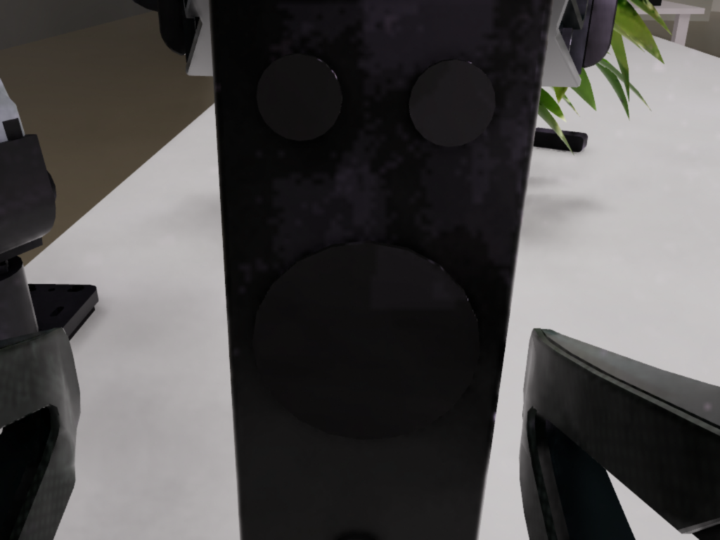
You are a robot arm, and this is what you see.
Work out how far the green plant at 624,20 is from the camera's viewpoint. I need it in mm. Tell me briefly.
I'd say 616 mm.
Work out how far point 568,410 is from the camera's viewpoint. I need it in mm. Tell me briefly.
I'd say 76 mm.
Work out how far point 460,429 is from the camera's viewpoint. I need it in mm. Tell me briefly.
I'd say 90 mm.
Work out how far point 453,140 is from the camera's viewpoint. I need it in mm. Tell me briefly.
I'd say 73 mm.
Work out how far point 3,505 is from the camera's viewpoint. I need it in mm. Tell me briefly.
I'd say 84 mm.
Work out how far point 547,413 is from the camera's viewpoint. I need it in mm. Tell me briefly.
I'd say 82 mm.
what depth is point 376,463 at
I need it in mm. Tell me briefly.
It's 92 mm away.
